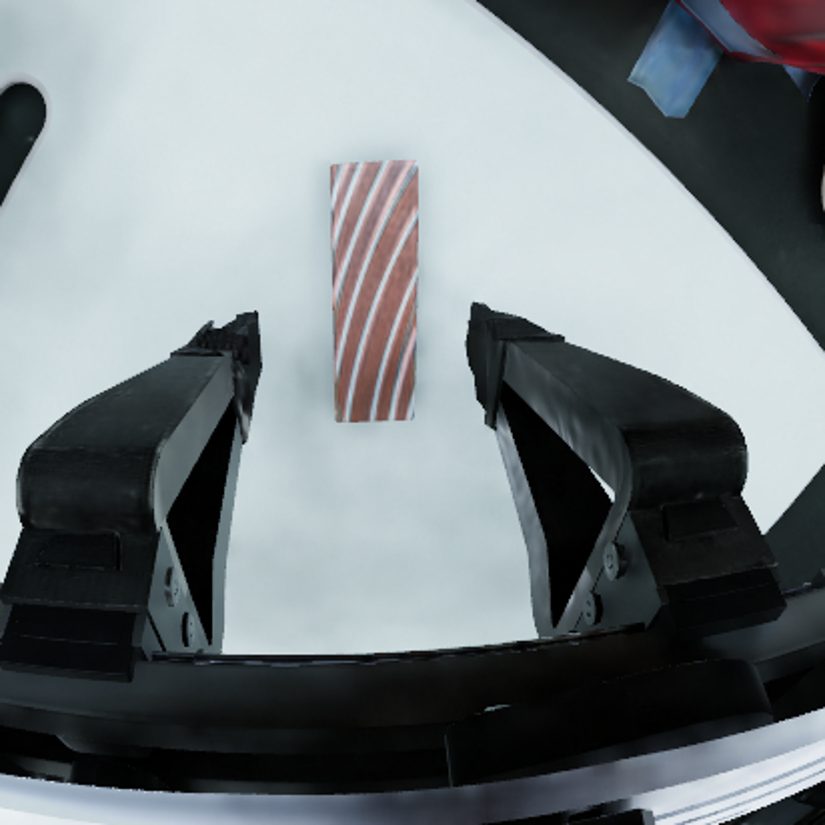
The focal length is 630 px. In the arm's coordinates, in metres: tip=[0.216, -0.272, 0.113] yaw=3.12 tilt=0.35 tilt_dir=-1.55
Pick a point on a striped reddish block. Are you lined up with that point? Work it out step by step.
Striped reddish block: pixel (367, 357)
Going straight down, the gripper lands at: (357, 294)
Gap right in the image ≈ 0.003 m
Gap up in the image ≈ -0.019 m
Image right, in the arm's axes = (cos(yaw), sin(yaw)) = (cos(3.12), sin(3.12)) = (-1.000, 0.022)
Image up, in the arm's axes = (-sin(yaw), cos(yaw)) = (-0.022, -1.000)
Move = gap right · image right + gap up · image up = 0.003 · (-1.000, 0.022) + (-0.019) · (-0.022, -1.000) = (-0.003, 0.019) m
New position = tip + move = (0.216, -0.272) + (-0.003, 0.019) = (0.213, -0.253) m
Distance to move = √((-0.003)² + 0.019²) = 0.019 m
Lined up (within 0.02 m)? 0.019 < 0.02, so yes
